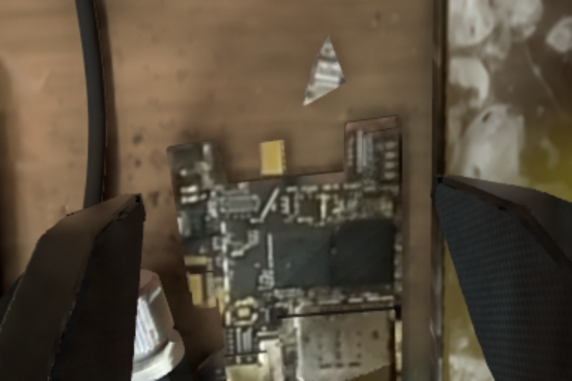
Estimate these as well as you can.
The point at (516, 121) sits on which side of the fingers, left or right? Right.
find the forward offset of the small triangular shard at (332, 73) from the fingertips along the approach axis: 1.6 cm.
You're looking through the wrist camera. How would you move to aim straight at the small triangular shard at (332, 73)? 1.0 cm right / 1.8 cm up.
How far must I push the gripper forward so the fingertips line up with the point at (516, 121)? 1.1 cm.
